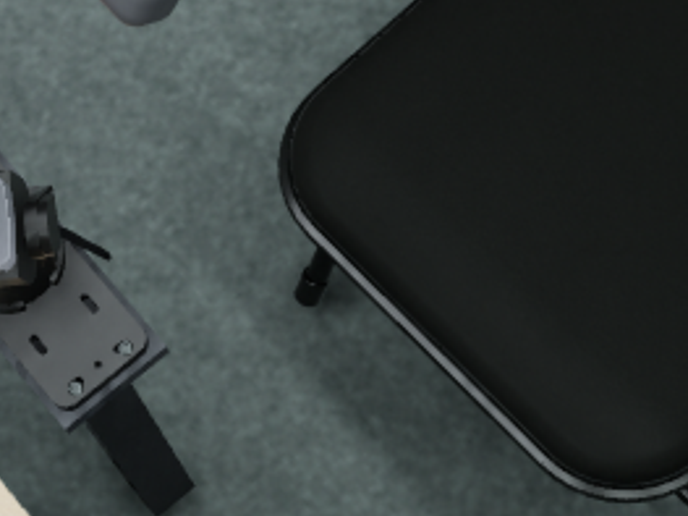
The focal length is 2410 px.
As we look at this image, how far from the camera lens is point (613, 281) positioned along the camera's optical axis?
5.381ft

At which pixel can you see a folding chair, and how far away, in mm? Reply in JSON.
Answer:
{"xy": [595, 195], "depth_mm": 1663}

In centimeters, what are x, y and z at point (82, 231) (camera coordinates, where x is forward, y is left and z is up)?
(214.3, 23.2, 2.3)

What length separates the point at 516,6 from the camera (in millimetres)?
1716

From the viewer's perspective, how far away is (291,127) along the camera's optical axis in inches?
68.11

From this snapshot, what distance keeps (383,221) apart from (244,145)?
0.505 meters

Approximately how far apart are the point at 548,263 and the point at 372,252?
0.122m

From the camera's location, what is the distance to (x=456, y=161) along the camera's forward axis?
1.679 m

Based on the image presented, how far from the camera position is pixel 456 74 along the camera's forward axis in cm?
170.1

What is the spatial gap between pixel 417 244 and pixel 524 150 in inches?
3.98

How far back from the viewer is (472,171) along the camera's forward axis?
167.5 centimetres

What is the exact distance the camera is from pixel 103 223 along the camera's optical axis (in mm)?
2144

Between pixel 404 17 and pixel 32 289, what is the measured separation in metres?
0.396

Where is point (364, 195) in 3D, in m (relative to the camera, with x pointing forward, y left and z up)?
(1.678, -0.015, 0.044)

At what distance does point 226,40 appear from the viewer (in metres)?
2.191
